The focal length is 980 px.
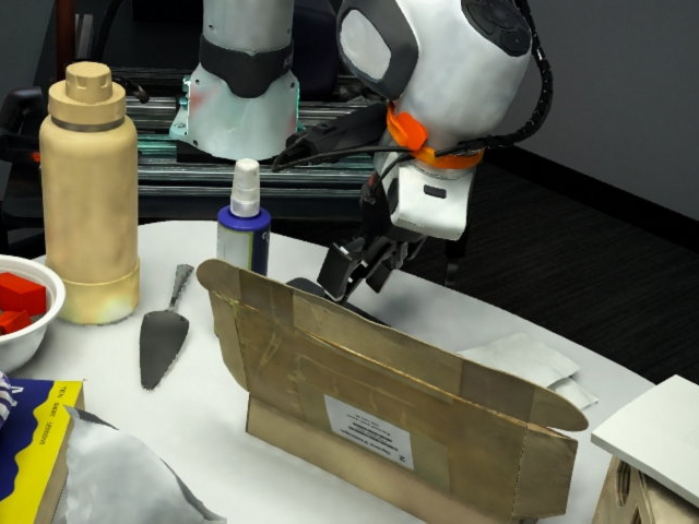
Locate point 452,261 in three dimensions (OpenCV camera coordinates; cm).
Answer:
(14.7, -0.1, 139.1)

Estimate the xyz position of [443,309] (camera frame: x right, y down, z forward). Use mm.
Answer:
(105, 53, 1089)

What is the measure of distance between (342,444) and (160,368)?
0.214 m

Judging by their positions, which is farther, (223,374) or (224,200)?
(224,200)

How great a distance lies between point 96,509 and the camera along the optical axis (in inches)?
20.35

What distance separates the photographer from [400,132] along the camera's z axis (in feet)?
2.784

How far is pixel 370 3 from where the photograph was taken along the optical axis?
0.835 metres

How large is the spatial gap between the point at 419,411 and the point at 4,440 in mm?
329

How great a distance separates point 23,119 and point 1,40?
0.908 m

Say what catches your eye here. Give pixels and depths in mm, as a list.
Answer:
- cardboard box (306, 388): 781 mm
- tan water bottle (107, 231): 944 mm
- spray bottle cap (250, 186): 911 mm
- cake server (154, 337): 964 mm

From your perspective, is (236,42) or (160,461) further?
(236,42)

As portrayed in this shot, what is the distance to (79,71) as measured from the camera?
0.884 m

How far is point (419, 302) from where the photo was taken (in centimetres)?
109.5

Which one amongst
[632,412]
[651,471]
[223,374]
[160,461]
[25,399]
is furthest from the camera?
[223,374]

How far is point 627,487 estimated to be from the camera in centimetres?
77.1

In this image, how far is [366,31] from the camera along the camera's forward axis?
0.840 meters

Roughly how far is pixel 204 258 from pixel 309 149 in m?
0.293

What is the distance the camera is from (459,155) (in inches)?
33.37
